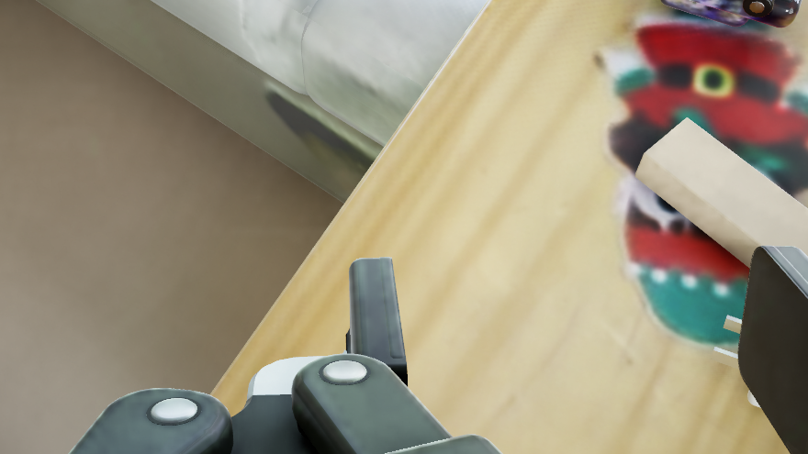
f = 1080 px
1. Range to pixel (600, 113)? In cm, please.
40 centimeters
2. lateral delta fingertips to pixel (737, 246)
In cm, please.
right 10 centimeters
3. My fingers vs pixel (600, 113): how far apart, left to right? In cm, please.
right 6 centimeters
4. How much lateral travel brings the tool tip in line with pixel (735, 119)? In cm, please.
right 11 centimeters
5. What advance is still needed to bring the fingertips level with pixel (737, 246)? In cm, please.
18 centimeters
